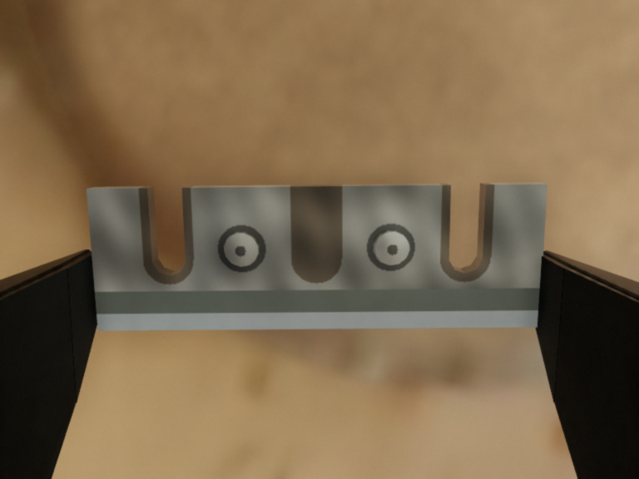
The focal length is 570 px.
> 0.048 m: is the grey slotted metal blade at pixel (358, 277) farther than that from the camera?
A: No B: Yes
B
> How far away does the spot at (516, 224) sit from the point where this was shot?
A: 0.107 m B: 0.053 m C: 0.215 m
A
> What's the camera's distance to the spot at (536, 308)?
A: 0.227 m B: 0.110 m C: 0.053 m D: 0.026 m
B
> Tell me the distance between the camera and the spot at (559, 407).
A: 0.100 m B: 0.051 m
A
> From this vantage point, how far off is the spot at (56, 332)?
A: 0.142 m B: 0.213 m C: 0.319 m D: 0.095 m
D
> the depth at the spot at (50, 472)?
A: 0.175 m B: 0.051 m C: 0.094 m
C
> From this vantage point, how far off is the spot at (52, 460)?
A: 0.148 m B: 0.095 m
B
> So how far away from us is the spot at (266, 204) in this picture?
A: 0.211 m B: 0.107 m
B
